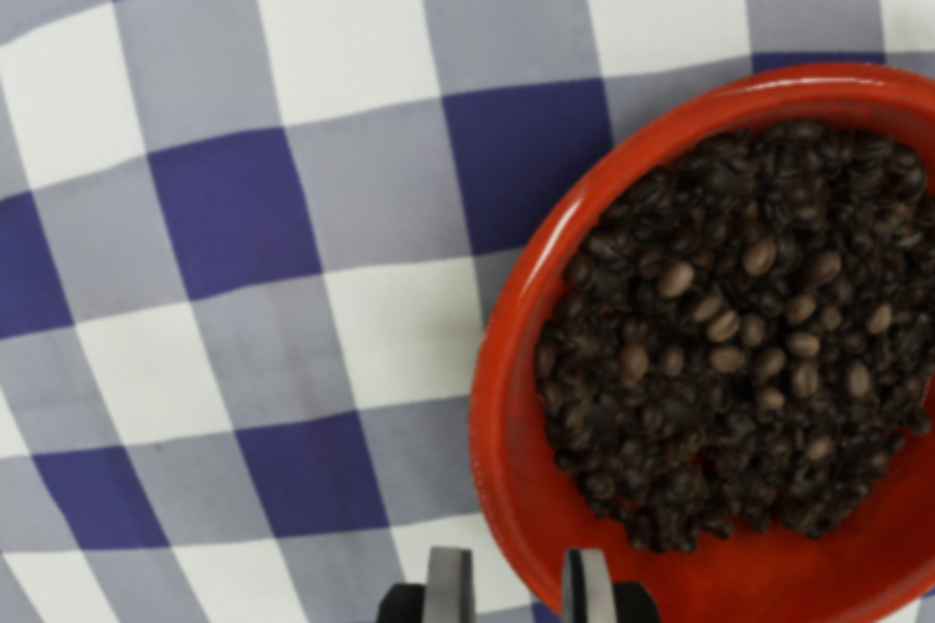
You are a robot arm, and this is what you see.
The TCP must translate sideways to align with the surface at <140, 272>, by 10.5 cm left.
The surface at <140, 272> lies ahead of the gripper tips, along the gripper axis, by 9.5 cm.
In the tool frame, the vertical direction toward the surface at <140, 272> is up.
